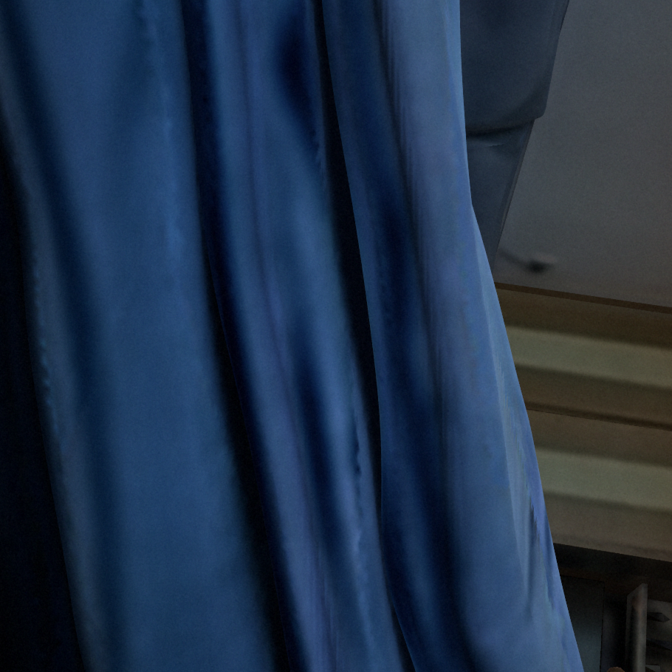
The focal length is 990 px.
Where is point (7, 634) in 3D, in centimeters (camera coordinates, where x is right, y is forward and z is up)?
(-5.5, 16.6, -5.0)

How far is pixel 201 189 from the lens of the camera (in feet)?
0.560

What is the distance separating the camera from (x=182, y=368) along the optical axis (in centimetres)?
16.9

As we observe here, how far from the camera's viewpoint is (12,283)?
0.161 meters

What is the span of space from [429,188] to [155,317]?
0.051 m

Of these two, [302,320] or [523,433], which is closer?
[302,320]

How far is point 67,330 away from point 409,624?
0.297 ft

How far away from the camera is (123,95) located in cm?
15.4

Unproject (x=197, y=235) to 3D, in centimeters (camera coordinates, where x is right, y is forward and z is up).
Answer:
(-2.4, 17.1, 1.7)

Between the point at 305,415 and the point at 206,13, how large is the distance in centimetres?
6.9

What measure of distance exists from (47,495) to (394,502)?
0.210 feet

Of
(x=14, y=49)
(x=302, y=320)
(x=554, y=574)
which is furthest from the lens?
(x=554, y=574)

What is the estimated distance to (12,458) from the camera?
0.164 meters

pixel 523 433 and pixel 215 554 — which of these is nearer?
pixel 215 554

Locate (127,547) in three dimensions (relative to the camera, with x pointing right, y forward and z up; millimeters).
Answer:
(-36, 171, -36)

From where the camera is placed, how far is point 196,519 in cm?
17.5

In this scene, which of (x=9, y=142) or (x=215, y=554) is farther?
(x=215, y=554)

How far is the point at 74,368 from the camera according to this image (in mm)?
163

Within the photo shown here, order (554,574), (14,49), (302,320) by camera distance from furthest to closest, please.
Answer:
(554,574), (302,320), (14,49)

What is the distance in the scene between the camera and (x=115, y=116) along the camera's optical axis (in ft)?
0.504

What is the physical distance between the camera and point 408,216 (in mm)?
174

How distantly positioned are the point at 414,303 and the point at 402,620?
0.221ft

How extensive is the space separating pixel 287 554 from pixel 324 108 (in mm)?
80
